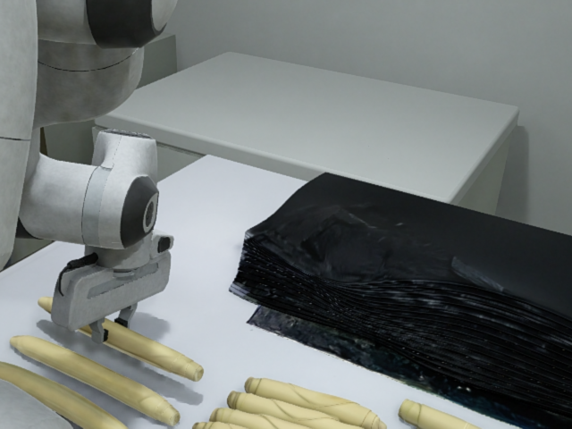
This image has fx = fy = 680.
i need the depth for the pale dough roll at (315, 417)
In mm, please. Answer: 818
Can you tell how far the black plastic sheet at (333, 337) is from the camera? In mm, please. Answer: 1036
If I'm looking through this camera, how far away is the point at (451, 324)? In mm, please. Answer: 980
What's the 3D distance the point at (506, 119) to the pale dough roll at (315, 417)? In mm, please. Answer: 1293
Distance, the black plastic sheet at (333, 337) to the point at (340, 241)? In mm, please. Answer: 179
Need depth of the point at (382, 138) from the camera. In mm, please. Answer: 1718
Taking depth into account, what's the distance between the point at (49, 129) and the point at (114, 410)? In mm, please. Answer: 1460
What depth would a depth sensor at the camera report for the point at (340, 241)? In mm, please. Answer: 1143
